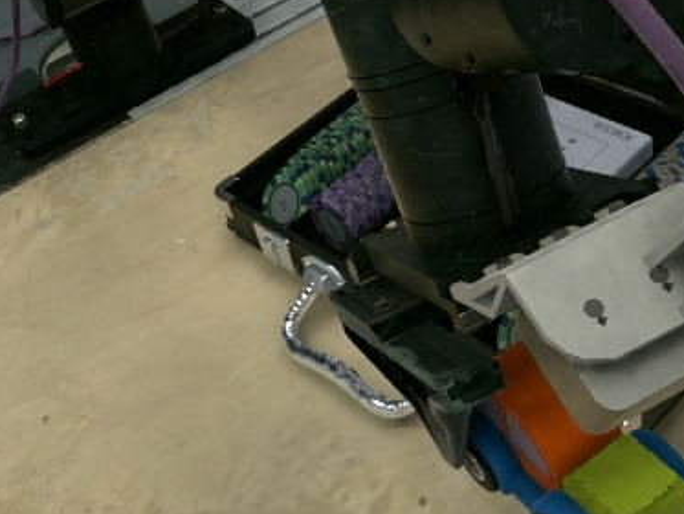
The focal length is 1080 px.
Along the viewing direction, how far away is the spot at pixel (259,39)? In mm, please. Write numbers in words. Eight hundred fifty-one millimetres.
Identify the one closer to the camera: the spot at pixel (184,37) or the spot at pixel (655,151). The spot at pixel (655,151).
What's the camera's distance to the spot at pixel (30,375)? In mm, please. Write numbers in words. Six hundred thirty-three millimetres.
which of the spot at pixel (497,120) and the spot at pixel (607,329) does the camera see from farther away The spot at pixel (497,120).
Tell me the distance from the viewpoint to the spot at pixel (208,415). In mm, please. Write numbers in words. Five hundred eighty-three millimetres.
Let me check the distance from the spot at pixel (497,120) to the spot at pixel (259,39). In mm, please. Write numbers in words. Five hundred fifty-one millimetres.
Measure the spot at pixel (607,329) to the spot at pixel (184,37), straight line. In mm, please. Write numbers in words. Six hundred thirty-four millimetres.
